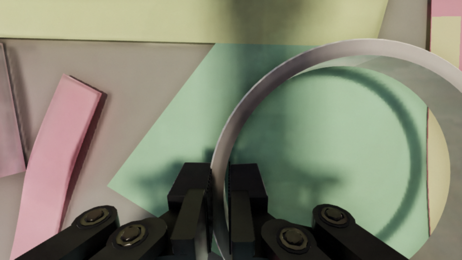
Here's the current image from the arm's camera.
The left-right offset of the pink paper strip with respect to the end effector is 7 centimetres to the left.
